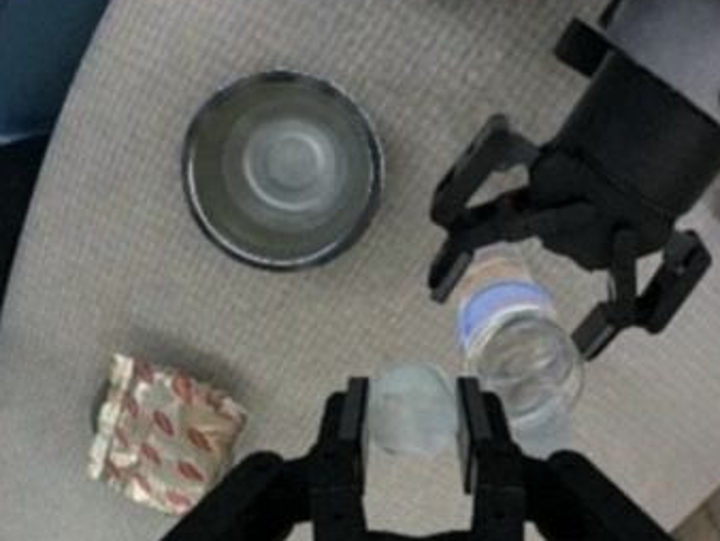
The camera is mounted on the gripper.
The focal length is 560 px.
Operator: Depth difference? the surface at column 141, row 116 vs. the surface at column 544, row 520.
Robot: 10.2 inches
Operator: Depth difference? the foil packet at column 190, row 433 vs. the surface at column 380, row 190.
Robot: 2.3 inches
Operator: Depth difference? the steel bowl at column 303, row 197 vs. the surface at column 522, row 22.
Robot: 2.2 inches
Operator: Depth difference? the surface at column 550, row 28 vs. the surface at column 672, row 165.
Robot: 5.8 inches
Operator: How far is it from the foil packet at column 190, row 433 over to the steel bowl at column 303, row 197?
Robot: 8.0 inches
Operator: i need the depth for the surface at column 669, row 420
Robot: 17.8 inches
Operator: Kindly provide the distance between the surface at column 672, row 165 and the surface at column 380, row 190.
Robot: 7.4 inches
